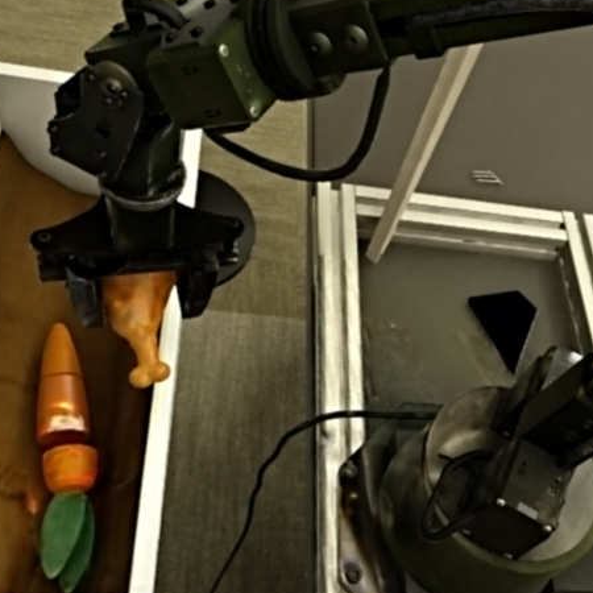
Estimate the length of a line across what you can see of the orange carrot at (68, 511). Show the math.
Actual size ≈ 14.7 cm
Endpoints: (65, 374), (70, 591)
Apparent size = √((70 - 65)² + (591 - 374)²) = 217 px
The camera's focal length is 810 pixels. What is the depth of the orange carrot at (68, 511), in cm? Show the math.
Distance from the camera = focal length × actual size / apparent size = 810 × 14.7 / 217 = 54.9 cm
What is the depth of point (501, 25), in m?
0.231
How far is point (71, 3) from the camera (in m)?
1.468
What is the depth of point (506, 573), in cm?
38.6
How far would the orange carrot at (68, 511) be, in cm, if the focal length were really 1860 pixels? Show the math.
Distance from the camera = focal length × actual size / apparent size = 1860 × 14.7 / 217 = 126.0 cm
